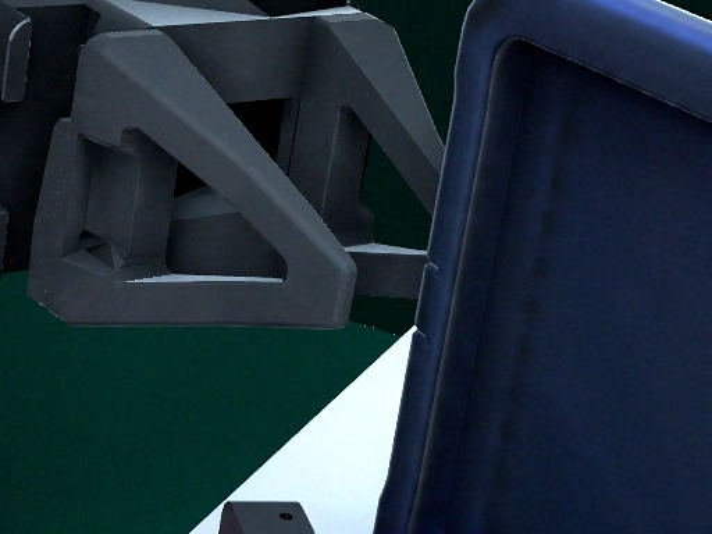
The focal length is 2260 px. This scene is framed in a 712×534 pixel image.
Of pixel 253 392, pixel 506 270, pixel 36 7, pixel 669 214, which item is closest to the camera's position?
pixel 669 214

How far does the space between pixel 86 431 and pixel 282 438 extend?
186mm

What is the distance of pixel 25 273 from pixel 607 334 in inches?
78.29

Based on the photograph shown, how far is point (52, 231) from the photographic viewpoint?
0.505 meters

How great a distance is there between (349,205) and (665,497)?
0.133 meters

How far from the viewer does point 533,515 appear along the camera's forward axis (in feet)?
1.530

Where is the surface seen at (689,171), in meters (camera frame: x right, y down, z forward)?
(0.062, -0.018, 0.422)

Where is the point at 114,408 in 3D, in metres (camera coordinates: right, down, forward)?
(-0.231, 0.135, 2.169)

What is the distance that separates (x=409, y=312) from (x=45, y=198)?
1.808 meters

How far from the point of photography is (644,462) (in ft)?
1.447

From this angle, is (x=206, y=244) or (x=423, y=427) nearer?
(x=423, y=427)

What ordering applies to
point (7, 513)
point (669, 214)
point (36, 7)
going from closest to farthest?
point (669, 214), point (36, 7), point (7, 513)

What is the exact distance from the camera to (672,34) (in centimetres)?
40.5

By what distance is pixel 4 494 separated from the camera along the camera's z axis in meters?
2.052

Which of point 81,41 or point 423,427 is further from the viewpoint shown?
point 81,41

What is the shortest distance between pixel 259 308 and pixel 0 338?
6.025 feet

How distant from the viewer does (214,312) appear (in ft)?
1.592

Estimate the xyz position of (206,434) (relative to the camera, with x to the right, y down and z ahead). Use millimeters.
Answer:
(-140, 157, 2127)

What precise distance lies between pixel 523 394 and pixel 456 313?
0.021 metres

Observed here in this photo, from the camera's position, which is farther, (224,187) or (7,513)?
(7,513)

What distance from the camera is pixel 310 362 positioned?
2231 millimetres

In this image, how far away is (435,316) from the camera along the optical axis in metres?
0.460

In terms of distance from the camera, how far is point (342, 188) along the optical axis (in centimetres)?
53.6
